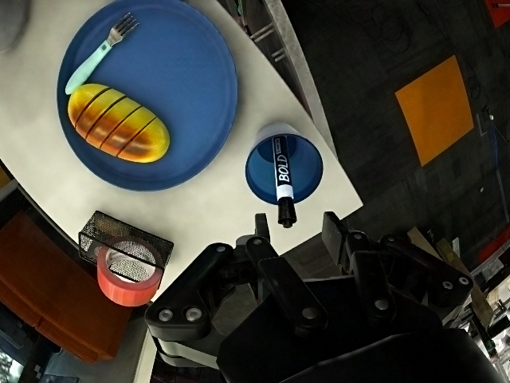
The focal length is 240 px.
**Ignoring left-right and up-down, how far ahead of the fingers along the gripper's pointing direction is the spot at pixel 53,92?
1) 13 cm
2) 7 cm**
1

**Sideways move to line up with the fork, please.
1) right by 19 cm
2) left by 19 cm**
2

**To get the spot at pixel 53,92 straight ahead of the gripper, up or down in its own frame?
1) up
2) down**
1

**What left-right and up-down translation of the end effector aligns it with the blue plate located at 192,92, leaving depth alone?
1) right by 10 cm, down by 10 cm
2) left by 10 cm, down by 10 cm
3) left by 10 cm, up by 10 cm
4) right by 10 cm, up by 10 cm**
3

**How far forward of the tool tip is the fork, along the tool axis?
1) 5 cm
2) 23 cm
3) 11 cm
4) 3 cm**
3

